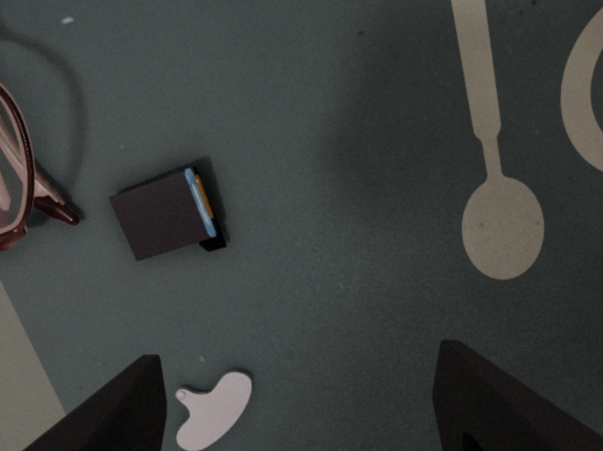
(1) Let's figure out how wide the dark display module at (170, 207) is. No need to be exact. Don't use digits.
Solution: three centimetres
(2) Please tell me the depth of the dark display module at (170, 207) as seen from the camera. No need to be exact. Don't use digits.
Solution: sixteen centimetres
